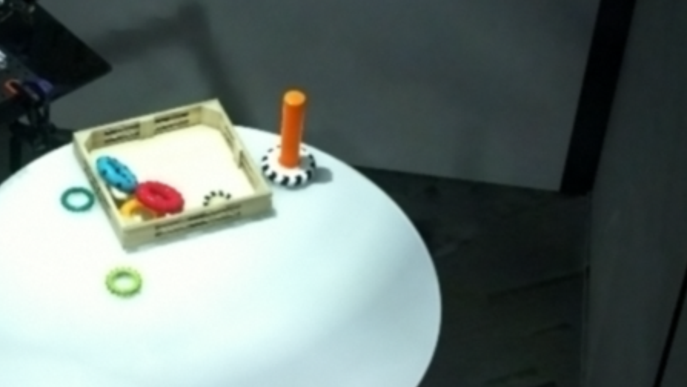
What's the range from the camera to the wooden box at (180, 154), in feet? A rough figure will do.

~15 feet.

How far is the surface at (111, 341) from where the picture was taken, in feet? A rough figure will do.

~14 feet.

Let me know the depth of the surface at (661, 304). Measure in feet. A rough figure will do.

~15 feet.

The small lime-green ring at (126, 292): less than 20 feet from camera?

Yes.

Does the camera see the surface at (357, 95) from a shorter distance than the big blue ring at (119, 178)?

No.

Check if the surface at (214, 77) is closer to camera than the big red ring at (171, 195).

No.

